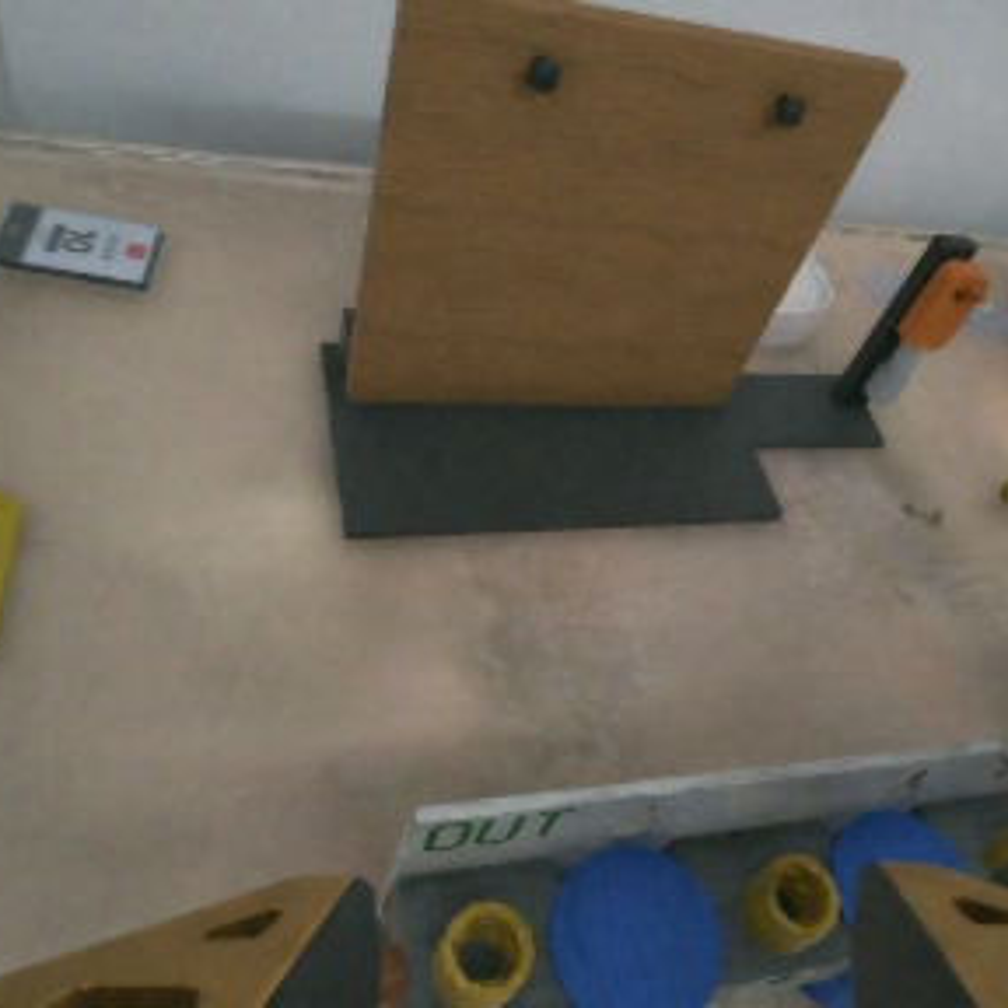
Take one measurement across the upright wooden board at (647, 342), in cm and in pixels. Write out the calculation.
Actual size ≈ 25.8 cm
Endpoints: (647, 14), (647, 528)
Size in pixels = 528 − 14 = 514 px
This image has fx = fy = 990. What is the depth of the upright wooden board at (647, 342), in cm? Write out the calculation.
Distance = focal length × actual size ÷ size in pixels = 990 × 25.8 ÷ 514 = 49.7 cm
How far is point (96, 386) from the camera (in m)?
0.50
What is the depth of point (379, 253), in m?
0.46
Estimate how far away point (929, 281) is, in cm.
56.4
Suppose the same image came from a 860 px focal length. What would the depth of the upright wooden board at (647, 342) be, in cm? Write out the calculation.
Distance = focal length × actual size ÷ size in pixels = 860 × 25.8 ÷ 514 = 43.2 cm
